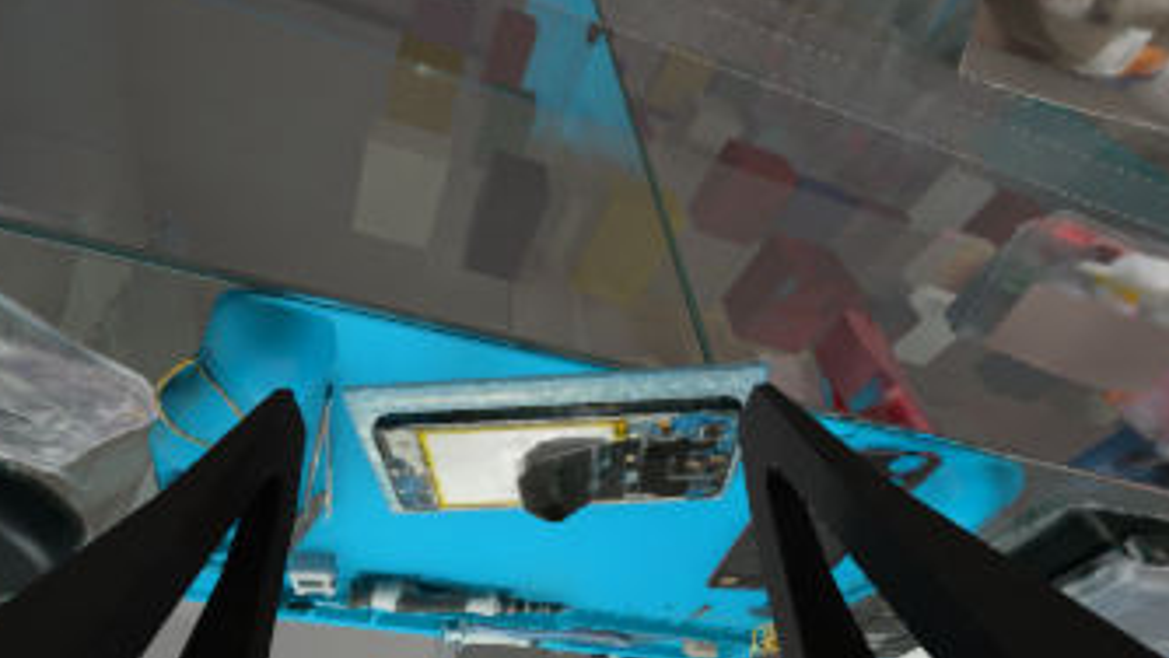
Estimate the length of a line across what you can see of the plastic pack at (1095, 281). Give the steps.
Physical size ≈ 14.0 cm
Edge pixels: (1064, 377), (1114, 224)
Size in the image = √((1114 − 1064)² + (377 − 224)²) = 161 px
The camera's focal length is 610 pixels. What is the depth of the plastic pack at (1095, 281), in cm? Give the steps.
Depth = focal length × physical size ÷ size in the image = 610 × 14.0 ÷ 161 = 53.0 cm
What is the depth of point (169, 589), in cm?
7.8
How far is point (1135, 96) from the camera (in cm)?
132.6
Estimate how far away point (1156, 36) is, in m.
1.19
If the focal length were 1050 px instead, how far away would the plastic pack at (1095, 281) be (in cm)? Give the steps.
Depth = focal length × physical size ÷ size in the image = 1050 × 14.0 ÷ 161 = 91.3 cm
